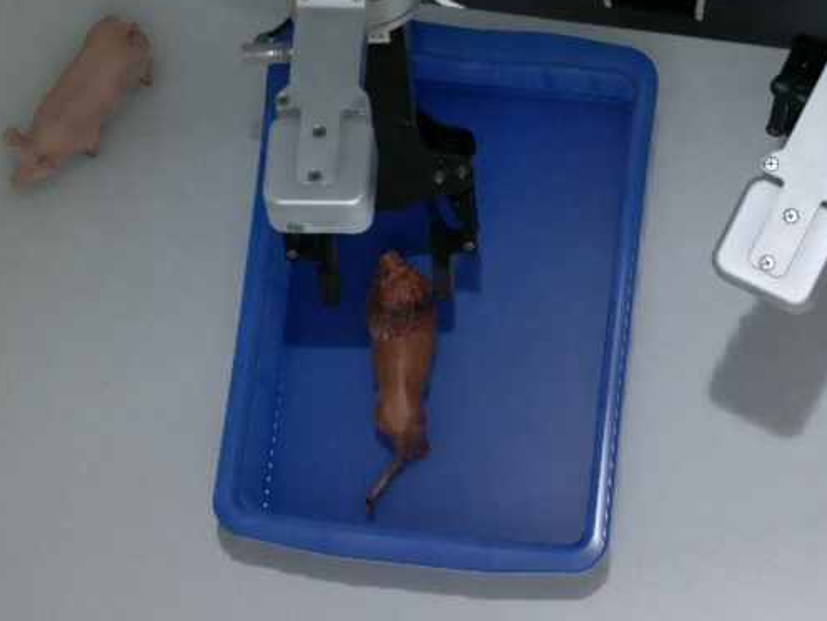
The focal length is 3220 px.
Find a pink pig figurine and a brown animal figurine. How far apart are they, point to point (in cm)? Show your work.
Pink pig figurine: pixel (79, 94), depth ≈ 153.2 cm
Brown animal figurine: pixel (408, 342), depth ≈ 147.9 cm
Offset in the image plane ≈ 19.4 cm
Depth offset = 153.2 - 147.9 = 5.3 cm
Distance = √(offset in the image plane² + depth offset²) = √(19.4² + 5.3²) = 20.1 cm
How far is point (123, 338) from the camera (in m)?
1.558
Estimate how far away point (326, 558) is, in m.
1.526
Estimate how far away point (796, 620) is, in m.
1.489
